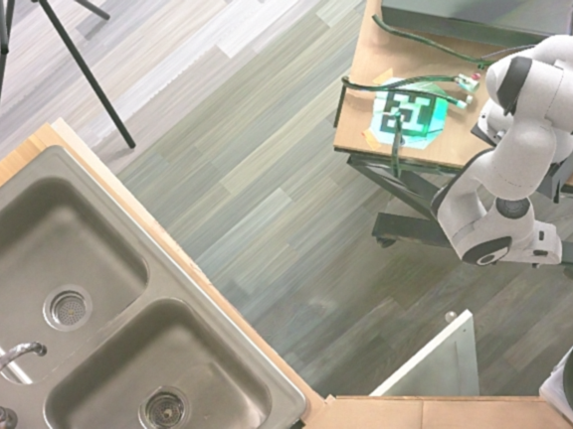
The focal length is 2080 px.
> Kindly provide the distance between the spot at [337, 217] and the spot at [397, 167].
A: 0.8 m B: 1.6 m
A
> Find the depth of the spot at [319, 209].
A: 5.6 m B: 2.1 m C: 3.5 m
A
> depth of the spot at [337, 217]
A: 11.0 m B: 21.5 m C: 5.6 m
C
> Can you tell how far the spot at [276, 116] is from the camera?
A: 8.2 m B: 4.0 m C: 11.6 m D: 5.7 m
D
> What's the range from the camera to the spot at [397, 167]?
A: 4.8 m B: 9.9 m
A
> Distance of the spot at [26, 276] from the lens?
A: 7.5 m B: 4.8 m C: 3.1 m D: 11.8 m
B
